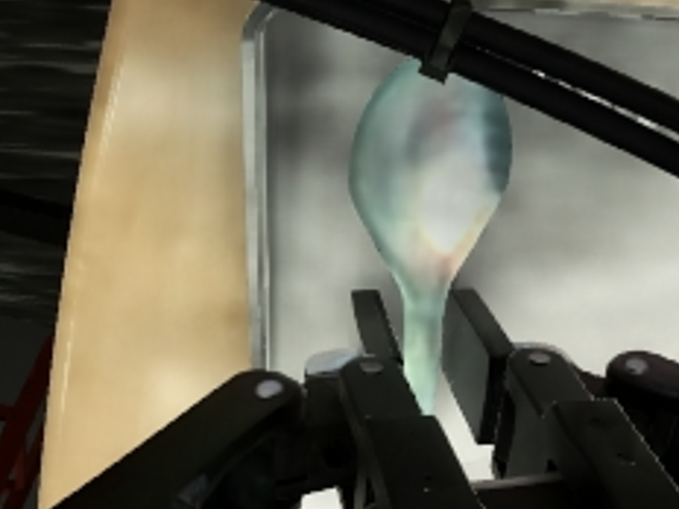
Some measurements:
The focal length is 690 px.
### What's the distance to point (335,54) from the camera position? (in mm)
It's about 137 millimeters away.

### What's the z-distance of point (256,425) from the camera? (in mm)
Close to 104 millimeters.

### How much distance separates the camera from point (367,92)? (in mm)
It's roughly 142 millimeters from the lens.

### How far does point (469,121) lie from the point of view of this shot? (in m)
Estimated at 0.141 meters.

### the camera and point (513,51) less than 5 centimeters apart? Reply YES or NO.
NO.

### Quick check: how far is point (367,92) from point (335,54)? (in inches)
0.4 inches

